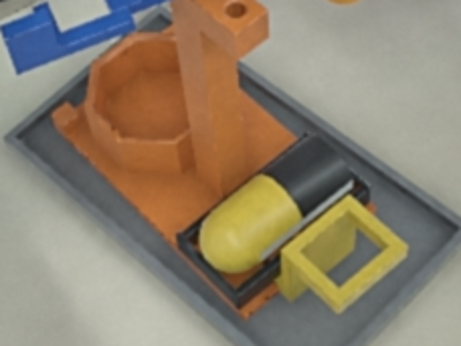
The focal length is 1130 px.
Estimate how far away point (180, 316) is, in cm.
57.5
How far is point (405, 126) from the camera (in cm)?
61.5
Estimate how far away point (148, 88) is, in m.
0.643
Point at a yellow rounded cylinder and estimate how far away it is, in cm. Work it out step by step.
Pixel: (233, 221)
Edge pixels: (208, 260), (287, 194)
Span in the image = sqrt((287 - 208)^2 + (260 - 194)^2) = 103 px
Real span: about 5.0 cm
Distance from the camera = focal length * real span / span in the image = 1130 * 5.0 / 103 = 54.9 cm
